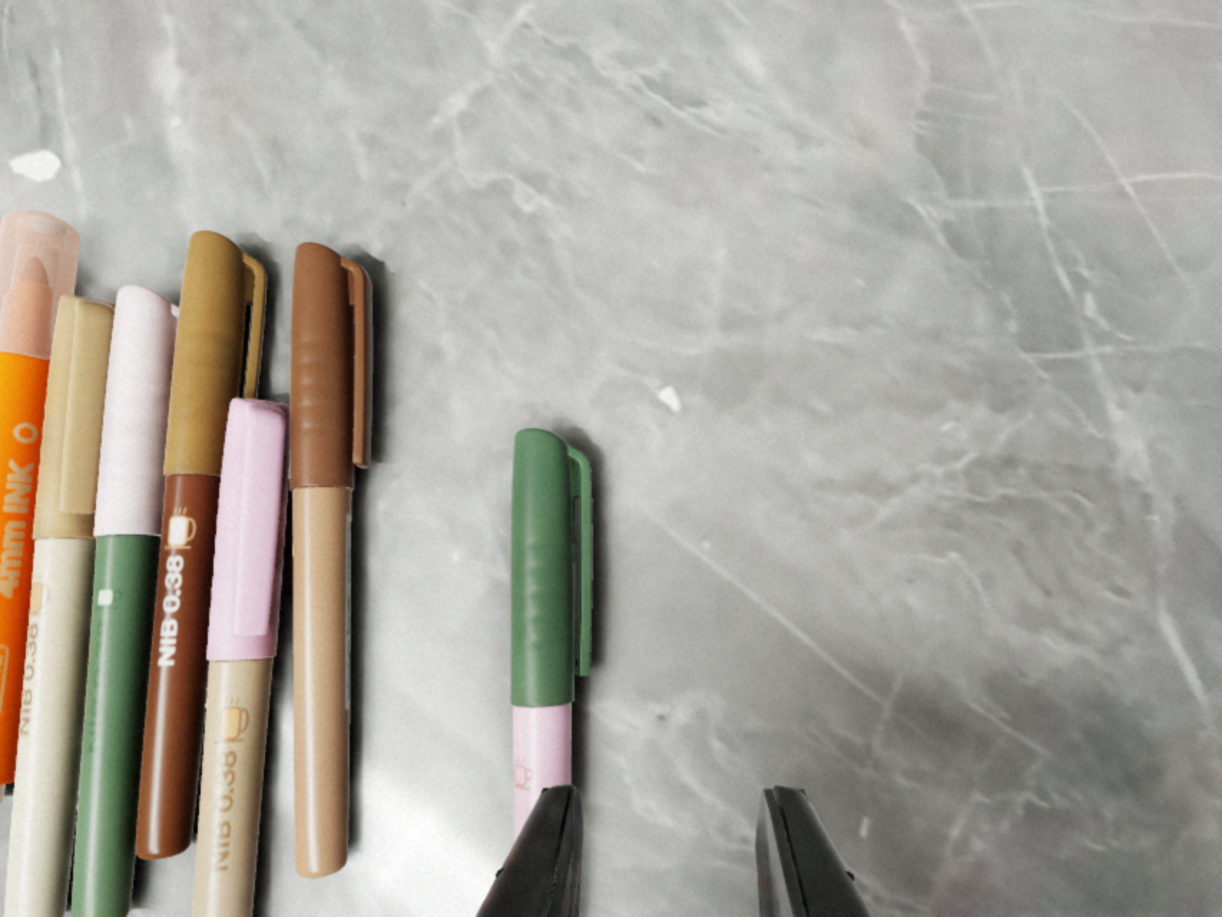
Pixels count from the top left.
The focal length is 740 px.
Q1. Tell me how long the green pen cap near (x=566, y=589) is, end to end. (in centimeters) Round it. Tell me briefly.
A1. Looks like 6cm.

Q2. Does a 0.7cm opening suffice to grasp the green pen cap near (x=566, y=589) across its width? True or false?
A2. False.

